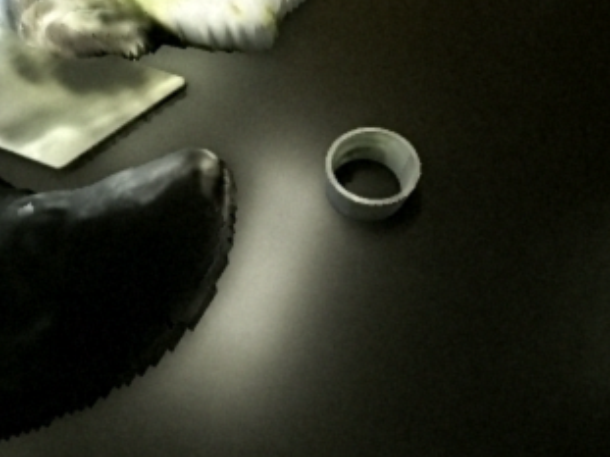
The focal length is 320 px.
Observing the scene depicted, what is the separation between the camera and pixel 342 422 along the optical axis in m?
0.283

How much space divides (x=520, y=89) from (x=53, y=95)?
22.79 inches

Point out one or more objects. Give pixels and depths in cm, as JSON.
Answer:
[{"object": "tape roll", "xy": [391, 150], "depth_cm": 33.9}]

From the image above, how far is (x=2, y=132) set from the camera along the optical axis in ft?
1.306

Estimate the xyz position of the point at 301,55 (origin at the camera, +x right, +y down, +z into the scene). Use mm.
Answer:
(-5, -226, 431)

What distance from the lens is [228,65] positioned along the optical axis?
431 millimetres

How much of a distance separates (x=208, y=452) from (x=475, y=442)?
0.766ft

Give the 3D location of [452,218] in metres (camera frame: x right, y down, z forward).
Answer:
(0.158, -0.010, 0.344)

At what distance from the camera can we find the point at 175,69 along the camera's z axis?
433mm

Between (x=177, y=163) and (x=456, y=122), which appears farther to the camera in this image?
(x=456, y=122)

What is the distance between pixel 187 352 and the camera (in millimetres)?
311

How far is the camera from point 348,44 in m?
0.434

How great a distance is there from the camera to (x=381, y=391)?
0.953 feet

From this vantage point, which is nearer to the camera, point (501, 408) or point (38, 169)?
point (501, 408)

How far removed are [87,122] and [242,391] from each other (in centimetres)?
36.0

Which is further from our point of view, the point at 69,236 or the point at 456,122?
the point at 456,122

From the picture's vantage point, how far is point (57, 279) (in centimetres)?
29.5

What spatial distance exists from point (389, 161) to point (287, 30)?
0.244m
